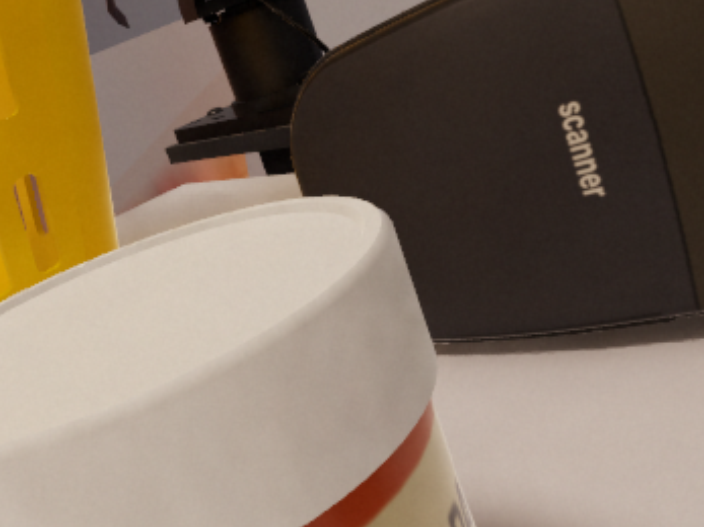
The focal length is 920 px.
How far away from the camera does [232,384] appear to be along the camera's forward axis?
6.3 centimetres

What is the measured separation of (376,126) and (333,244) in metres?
0.101

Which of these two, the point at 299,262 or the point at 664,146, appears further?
the point at 664,146

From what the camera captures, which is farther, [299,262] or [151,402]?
[299,262]

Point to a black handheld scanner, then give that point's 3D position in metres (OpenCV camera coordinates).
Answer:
(662, 197), at (0.052, -0.011, 0.158)

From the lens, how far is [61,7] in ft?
0.772

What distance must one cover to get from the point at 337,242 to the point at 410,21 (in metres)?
0.100

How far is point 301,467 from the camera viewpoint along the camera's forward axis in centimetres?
6.7

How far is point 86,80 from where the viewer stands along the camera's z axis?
0.246 metres

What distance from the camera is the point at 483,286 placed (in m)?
0.180

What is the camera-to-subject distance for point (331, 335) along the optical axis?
0.069 meters

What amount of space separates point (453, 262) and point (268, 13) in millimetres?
401

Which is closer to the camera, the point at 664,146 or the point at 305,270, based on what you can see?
the point at 305,270

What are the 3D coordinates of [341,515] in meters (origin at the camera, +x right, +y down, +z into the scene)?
(-0.001, 0.020, 0.072)

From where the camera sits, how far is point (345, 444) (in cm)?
7.0

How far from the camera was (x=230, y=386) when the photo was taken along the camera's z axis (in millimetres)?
63

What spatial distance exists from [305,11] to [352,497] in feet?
1.724

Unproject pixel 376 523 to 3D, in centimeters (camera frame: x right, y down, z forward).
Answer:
(0.2, 2.1, 7.4)
